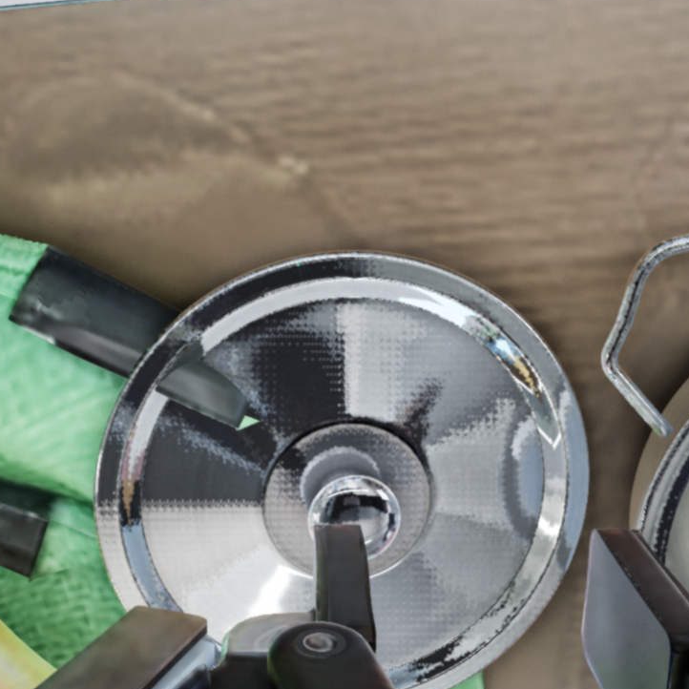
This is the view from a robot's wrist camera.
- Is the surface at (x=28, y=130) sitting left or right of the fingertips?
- Pretty sure it's left.
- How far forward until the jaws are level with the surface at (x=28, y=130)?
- About 54 millimetres along the axis.
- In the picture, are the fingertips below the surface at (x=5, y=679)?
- No.
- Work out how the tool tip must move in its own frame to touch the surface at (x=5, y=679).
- The gripper should go 83 millimetres to the left, 32 millimetres down and 23 millimetres forward.
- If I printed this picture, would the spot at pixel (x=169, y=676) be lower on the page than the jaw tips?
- Yes.
